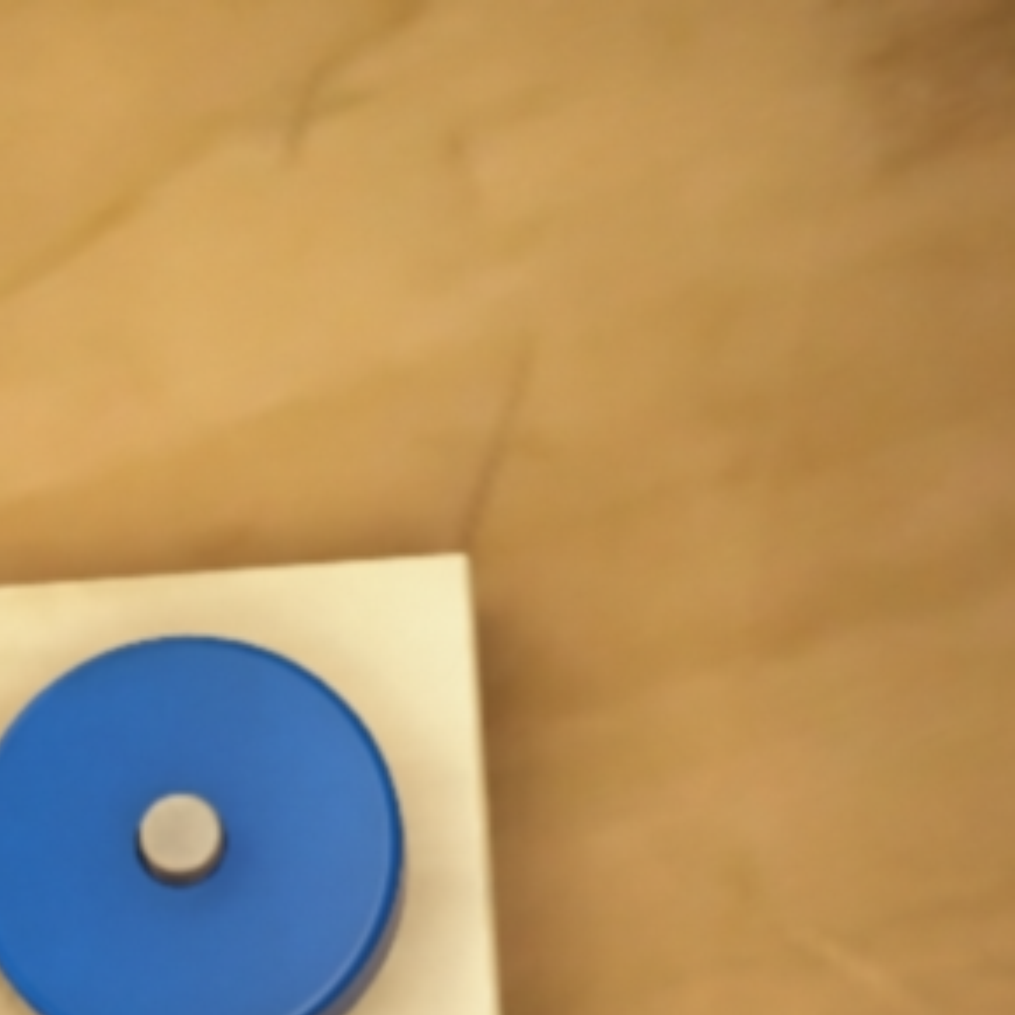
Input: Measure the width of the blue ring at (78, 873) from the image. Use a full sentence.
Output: The span of the blue ring at (78, 873) from edge to edge is 37 mm.
